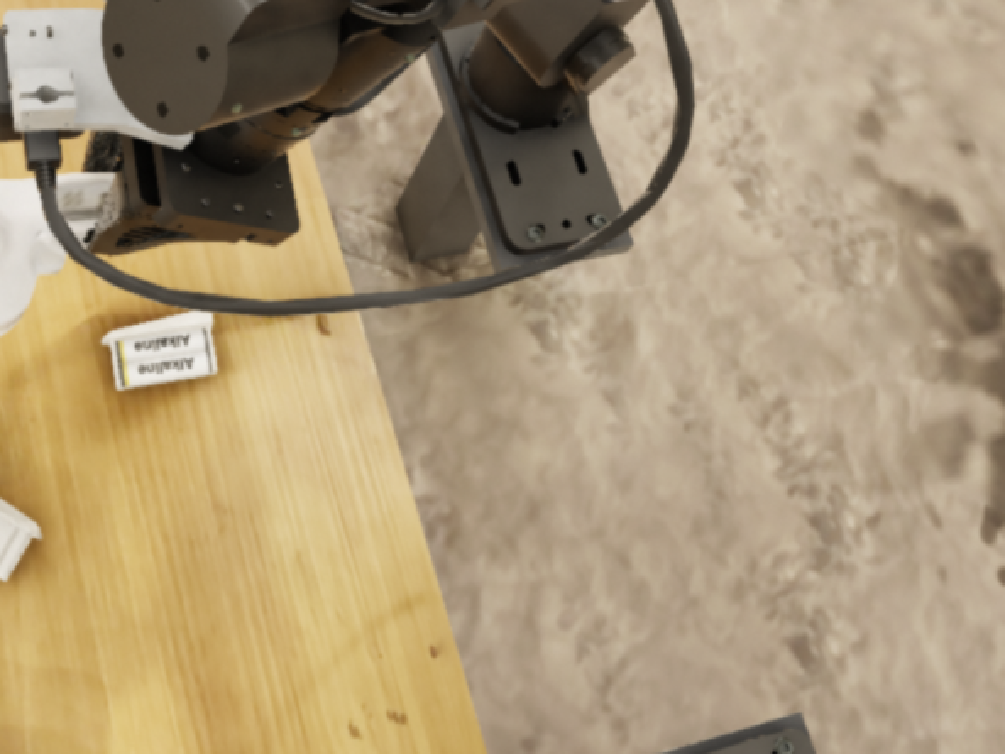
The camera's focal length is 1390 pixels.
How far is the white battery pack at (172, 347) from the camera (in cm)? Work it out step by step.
Physical size ≈ 5.0 cm
Edge pixels: (112, 358), (213, 341)
Size in the image = √((213 − 112)² + (358 − 341)²) = 102 px
Distance from the camera = focal length × physical size ÷ size in the image = 1390 × 5.0 ÷ 102 = 68.1 cm
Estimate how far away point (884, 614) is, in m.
0.93
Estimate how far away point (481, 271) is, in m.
0.98
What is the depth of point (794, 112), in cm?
109.0
